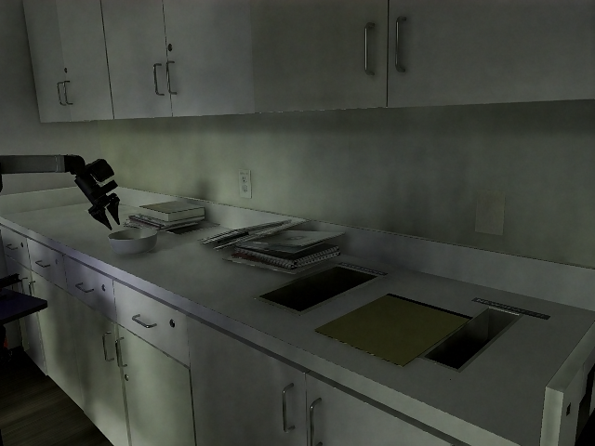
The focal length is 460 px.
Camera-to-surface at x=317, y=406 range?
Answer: Roughly 0.93 m.
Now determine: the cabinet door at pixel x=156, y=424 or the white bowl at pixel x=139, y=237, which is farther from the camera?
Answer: The white bowl.
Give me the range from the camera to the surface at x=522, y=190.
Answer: Roughly 1.16 m.
